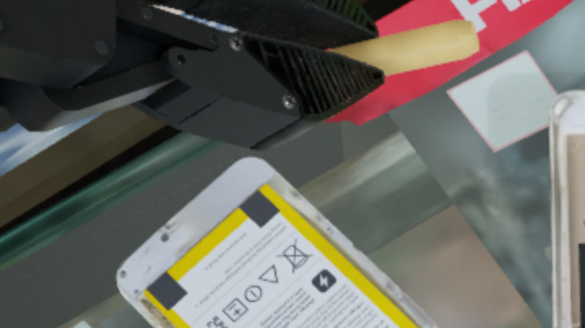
What's the camera depth reading for the open white phone at pixel x=242, y=317 in inches? Leave out the unit. 33.0
Guess how far the tan handled screwdriver at pixel x=450, y=47 is from the lens. (in inches) Leave out the unit. 28.2
is the spot at x=226, y=112 closer than 14 inches to the camera
(yes/no) no
Depth comparison between the spot at x=553, y=322 and the spot at x=187, y=44: which is farther? spot at x=553, y=322
Is the camera more than 50 inches away from the spot at x=459, y=47? (yes/no) no
